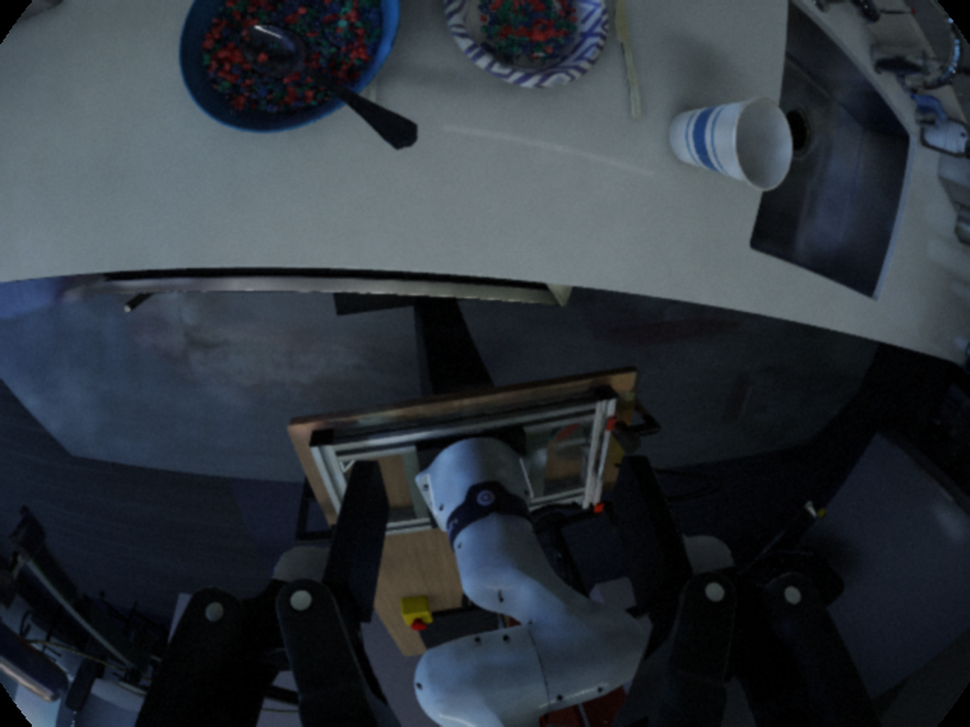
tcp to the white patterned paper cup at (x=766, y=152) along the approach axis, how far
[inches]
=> 11.0 inches
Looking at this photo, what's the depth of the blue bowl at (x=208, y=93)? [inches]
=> 8.2 inches
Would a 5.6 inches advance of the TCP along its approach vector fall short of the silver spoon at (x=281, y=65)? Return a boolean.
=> true
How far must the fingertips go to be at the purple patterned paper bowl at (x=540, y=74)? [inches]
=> 12.5 inches
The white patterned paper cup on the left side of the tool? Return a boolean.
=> false
